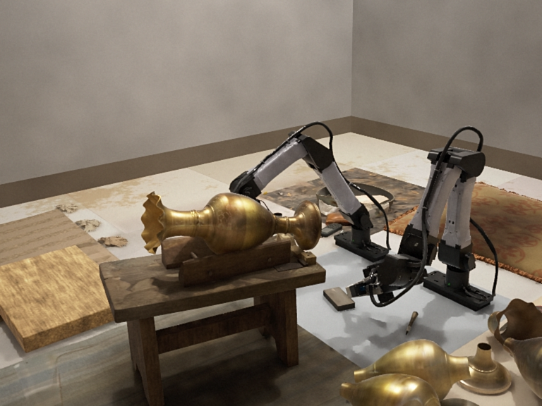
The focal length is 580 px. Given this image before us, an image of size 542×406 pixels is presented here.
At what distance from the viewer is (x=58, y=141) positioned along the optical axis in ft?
8.163

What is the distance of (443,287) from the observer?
1625 millimetres

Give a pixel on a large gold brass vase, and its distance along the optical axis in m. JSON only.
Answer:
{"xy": [245, 228], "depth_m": 1.228}

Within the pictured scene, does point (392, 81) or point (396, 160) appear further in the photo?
point (392, 81)

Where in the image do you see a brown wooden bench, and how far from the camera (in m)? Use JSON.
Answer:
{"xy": [259, 276], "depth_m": 1.254}

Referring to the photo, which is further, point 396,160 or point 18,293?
point 396,160

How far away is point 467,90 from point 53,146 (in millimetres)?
1891

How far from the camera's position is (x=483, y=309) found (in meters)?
1.566

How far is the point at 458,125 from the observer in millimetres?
2841

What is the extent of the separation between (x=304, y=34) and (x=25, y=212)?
1666mm

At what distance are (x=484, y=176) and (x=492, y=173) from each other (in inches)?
2.86

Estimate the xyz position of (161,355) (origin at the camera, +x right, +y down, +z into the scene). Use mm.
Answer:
(-265, 368, 1408)

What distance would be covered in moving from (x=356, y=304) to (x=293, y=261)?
14.22 inches

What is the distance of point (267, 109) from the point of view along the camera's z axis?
10.117 ft

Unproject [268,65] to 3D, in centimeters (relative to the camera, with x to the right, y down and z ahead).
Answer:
(-1.3, -71.1, 301.2)

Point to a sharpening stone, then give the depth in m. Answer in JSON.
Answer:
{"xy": [341, 302], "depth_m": 1.586}

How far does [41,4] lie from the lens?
2308 mm

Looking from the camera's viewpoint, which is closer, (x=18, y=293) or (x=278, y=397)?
(x=278, y=397)

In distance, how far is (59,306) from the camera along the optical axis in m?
1.549

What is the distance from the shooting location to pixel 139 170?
274.5 cm
